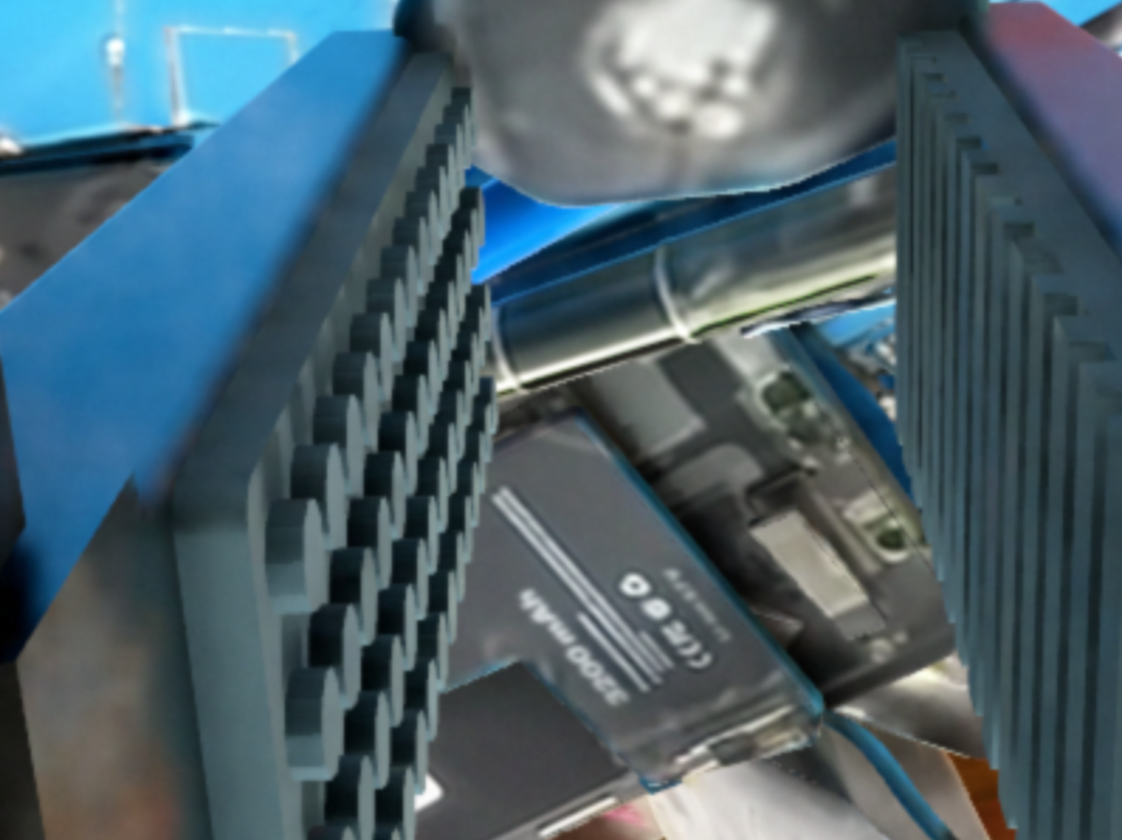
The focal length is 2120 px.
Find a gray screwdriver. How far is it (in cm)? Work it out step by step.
Pixel: (534, 331)
Endpoints: (677, 236), (710, 337)
Size in pixels = √((710 - 677)² + (337 - 236)²) = 106 px
Physical size ≈ 1.3 cm
Distance = focal length · physical size / size in pixels = 2120 · 1.3 / 106 = 26.0 cm
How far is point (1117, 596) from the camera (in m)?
0.056
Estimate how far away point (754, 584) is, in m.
0.284
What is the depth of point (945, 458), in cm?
9.3
